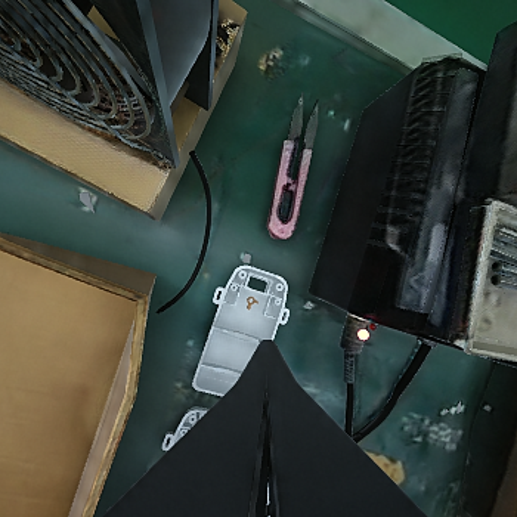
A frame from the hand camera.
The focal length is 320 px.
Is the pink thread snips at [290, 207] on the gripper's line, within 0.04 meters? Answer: yes
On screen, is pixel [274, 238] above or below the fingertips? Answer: above
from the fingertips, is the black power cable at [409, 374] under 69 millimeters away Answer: no
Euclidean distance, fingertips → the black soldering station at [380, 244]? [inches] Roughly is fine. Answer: 4 inches
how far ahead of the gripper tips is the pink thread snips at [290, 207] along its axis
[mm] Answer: 134 millimeters
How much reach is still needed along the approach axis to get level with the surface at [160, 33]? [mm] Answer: 14 millimeters
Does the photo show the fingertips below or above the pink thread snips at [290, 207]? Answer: below
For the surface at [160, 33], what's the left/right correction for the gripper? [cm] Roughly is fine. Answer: 3 centimeters left
